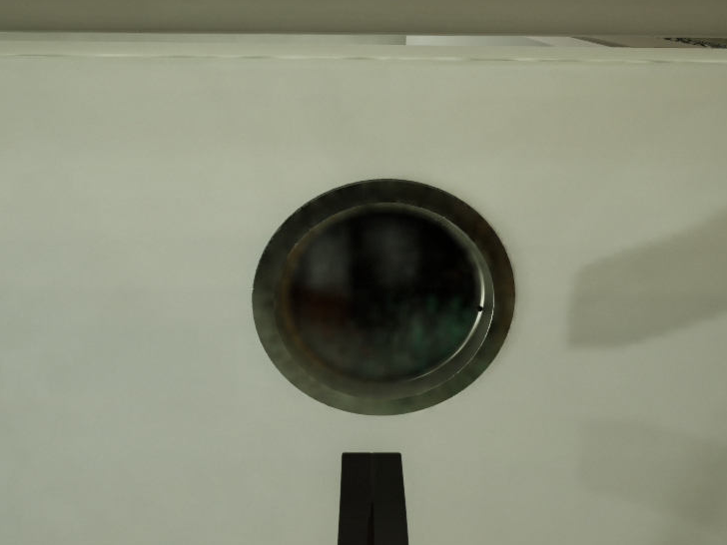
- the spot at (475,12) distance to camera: 187mm
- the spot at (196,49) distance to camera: 153mm
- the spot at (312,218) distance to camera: 151mm
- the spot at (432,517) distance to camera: 187mm
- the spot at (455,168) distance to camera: 148mm
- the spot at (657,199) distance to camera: 152mm
